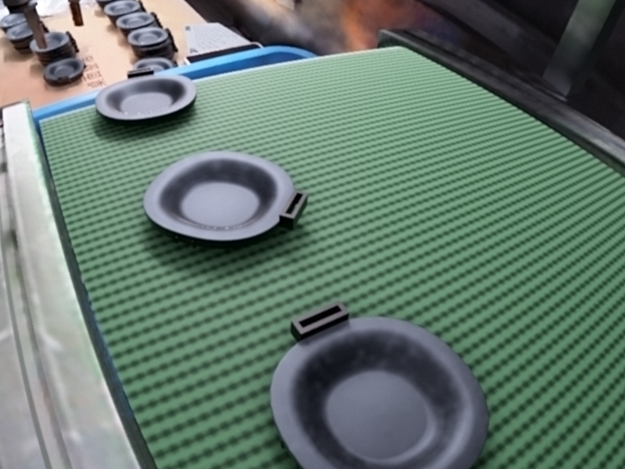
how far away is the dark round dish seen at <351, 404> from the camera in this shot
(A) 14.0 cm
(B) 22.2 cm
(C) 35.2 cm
(A) 14.0 cm

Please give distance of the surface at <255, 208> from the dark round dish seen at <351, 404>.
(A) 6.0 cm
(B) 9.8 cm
(B) 9.8 cm

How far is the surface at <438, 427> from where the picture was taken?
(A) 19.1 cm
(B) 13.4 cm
(B) 13.4 cm

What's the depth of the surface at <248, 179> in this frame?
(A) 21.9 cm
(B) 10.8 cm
(A) 21.9 cm

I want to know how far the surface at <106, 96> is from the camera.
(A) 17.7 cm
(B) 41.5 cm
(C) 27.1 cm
(C) 27.1 cm

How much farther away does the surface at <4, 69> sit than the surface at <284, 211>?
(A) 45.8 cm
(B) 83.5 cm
(A) 45.8 cm

